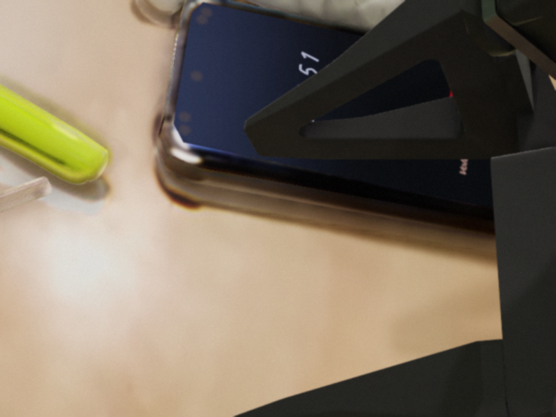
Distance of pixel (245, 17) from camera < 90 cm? yes
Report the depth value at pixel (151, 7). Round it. 60 cm
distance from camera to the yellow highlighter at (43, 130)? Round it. 53 cm
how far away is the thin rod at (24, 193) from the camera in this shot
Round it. 53 cm
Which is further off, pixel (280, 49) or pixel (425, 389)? pixel (280, 49)
